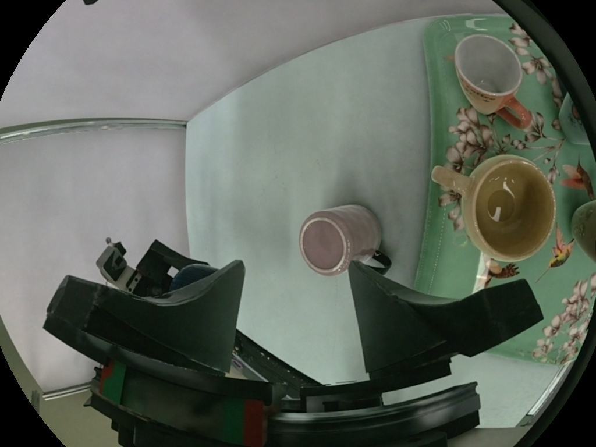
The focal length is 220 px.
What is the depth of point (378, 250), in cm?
29.7
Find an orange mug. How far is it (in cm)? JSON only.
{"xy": [483, 60], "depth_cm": 13.4}
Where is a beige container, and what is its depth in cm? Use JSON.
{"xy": [518, 194], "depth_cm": 16.0}
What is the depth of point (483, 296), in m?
0.034
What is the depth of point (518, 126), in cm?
12.8
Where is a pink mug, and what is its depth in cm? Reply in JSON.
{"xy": [339, 226], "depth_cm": 25.2}
